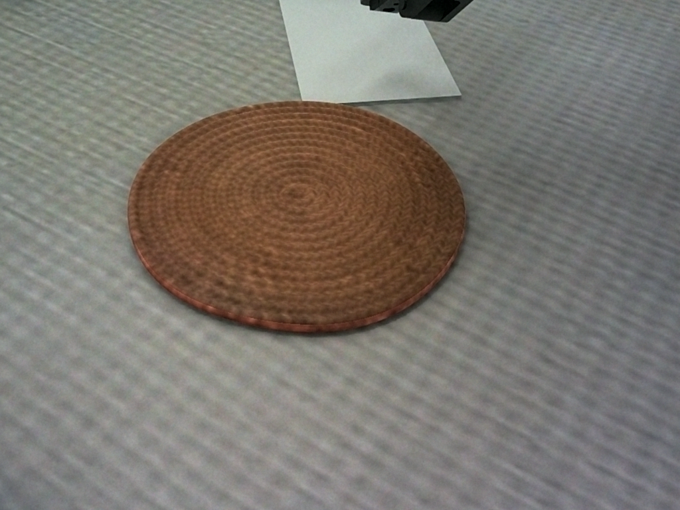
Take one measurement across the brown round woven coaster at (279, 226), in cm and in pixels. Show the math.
Actual size ≈ 15.5 cm
Edge pixels: (127, 216), (465, 216)
Apparent size = 465 − 127 = 338 px
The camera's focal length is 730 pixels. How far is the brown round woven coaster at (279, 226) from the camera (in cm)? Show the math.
Depth = focal length × actual size ÷ apparent size = 730 × 15.5 ÷ 338 = 33.5 cm
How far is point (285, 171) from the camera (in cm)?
35.5
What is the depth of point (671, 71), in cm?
45.2
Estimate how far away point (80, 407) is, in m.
0.266
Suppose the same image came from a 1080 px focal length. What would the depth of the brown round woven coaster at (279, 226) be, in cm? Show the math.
Depth = focal length × actual size ÷ apparent size = 1080 × 15.5 ÷ 338 = 49.5 cm
